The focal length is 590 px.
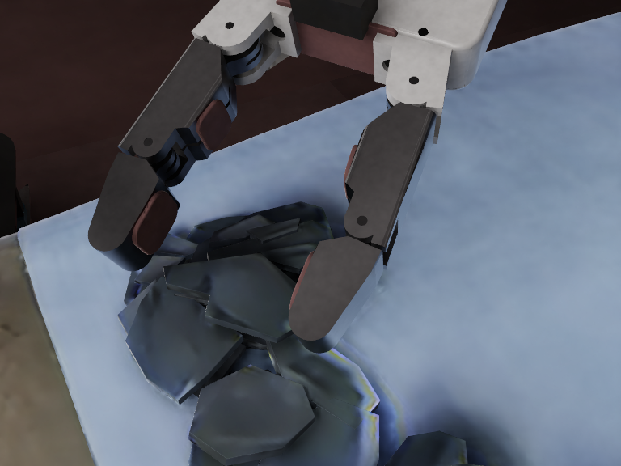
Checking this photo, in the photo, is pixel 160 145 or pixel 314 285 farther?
pixel 160 145

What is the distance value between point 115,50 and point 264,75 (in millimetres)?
513

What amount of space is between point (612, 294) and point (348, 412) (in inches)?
7.53

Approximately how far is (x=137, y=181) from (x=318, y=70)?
181.6 cm

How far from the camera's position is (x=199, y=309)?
0.325 meters

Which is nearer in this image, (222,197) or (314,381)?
(314,381)

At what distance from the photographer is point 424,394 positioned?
32.0 centimetres

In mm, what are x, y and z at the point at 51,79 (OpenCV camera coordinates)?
(-811, -480, 1862)

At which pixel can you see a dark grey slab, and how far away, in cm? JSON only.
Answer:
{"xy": [256, 312], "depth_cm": 31.6}

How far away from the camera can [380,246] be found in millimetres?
273

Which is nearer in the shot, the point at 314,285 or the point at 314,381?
the point at 314,285

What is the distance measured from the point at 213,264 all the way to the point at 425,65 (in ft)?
0.509

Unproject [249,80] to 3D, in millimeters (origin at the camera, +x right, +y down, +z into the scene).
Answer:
(-36, -90, 353)

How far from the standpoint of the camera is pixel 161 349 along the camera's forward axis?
32.1 centimetres

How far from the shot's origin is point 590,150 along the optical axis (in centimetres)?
45.1

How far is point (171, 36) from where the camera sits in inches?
82.56

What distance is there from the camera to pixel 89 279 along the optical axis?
1.221 ft

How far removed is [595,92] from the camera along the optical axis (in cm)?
51.0
